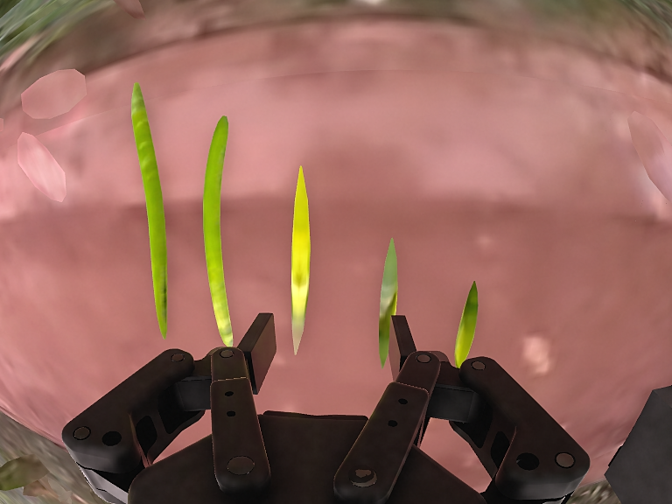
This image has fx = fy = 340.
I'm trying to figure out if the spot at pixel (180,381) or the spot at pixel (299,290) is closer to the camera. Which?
The spot at pixel (180,381)
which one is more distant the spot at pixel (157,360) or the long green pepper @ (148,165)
The long green pepper @ (148,165)
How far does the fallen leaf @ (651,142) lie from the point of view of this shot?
17.2 cm
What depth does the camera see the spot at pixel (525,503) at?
5.5 cm
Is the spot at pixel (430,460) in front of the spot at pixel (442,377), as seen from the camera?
Yes
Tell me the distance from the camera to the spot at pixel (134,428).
7.7 cm
